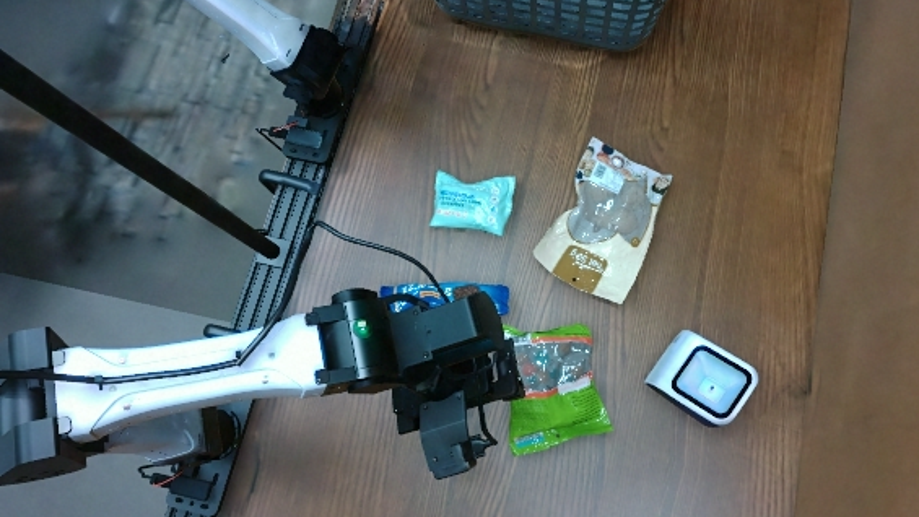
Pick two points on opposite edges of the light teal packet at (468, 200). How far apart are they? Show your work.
Physical size: about 11.3 cm
Opposite edges: (436, 196), (512, 207)
Size in the image = sqrt((512 - 436)^2 + (207 - 196)^2) = 77 px
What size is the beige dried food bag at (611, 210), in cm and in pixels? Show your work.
Physical size: about 21.1 cm
Opposite edges: (574, 286), (635, 162)
Size in the image = sqrt((635 - 574)^2 + (286 - 162)^2) = 138 px
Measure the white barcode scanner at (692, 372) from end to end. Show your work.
Physical size: about 12.2 cm
Opposite edges: (663, 353), (743, 406)
Size in the image = sqrt((743 - 663)^2 + (406 - 353)^2) = 96 px
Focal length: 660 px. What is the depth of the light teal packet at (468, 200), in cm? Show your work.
Depth = focal length * physical size / size in the image = 660 * 11.3 / 77 = 96.9 cm
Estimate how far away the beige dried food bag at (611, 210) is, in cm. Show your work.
Depth = focal length * physical size / size in the image = 660 * 21.1 / 138 = 100.9 cm
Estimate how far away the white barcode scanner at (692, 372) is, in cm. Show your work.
Depth = focal length * physical size / size in the image = 660 * 12.2 / 96 = 83.9 cm
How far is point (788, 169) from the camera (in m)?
0.995
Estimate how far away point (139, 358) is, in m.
0.481
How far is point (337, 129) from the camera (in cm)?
98.1
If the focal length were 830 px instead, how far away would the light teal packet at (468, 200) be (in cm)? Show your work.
Depth = focal length * physical size / size in the image = 830 * 11.3 / 77 = 121.8 cm
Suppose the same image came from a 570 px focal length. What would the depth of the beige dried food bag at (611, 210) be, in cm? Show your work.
Depth = focal length * physical size / size in the image = 570 * 21.1 / 138 = 87.2 cm
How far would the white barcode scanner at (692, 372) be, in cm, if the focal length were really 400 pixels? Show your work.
Depth = focal length * physical size / size in the image = 400 * 12.2 / 96 = 50.8 cm
